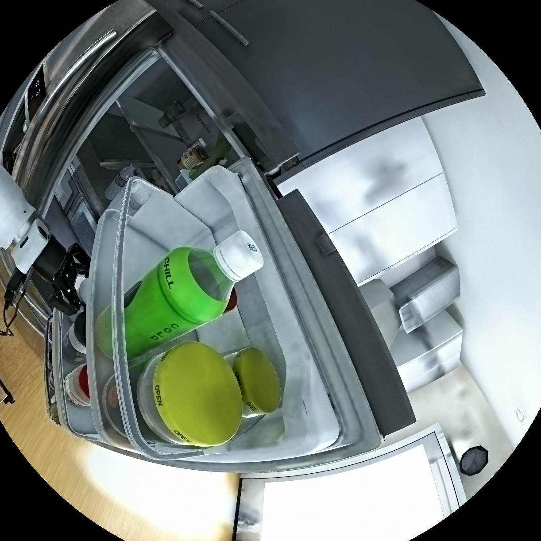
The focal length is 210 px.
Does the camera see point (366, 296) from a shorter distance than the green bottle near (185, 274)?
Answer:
no
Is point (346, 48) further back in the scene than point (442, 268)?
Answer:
no
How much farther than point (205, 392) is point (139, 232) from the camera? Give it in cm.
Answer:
19.1
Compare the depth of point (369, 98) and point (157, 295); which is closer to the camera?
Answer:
point (157, 295)
